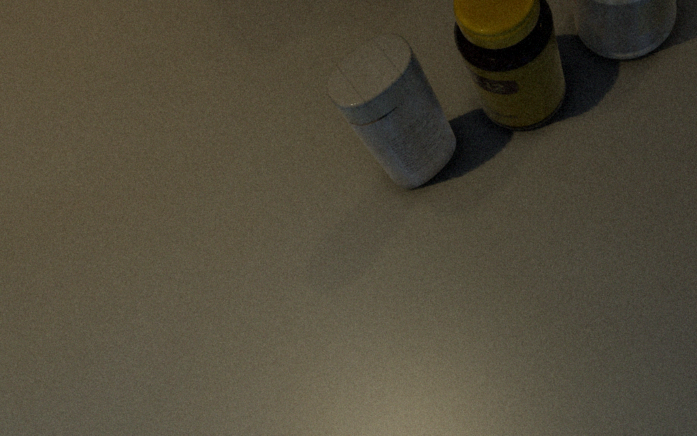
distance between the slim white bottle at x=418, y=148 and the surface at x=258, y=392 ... 16.7 centimeters.
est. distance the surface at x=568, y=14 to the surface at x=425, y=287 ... 18.2 centimeters.
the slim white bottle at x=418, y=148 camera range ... 50.7 centimeters.
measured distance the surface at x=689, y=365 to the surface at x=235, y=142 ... 29.8 centimeters.
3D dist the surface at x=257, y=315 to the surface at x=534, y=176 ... 18.0 centimeters.
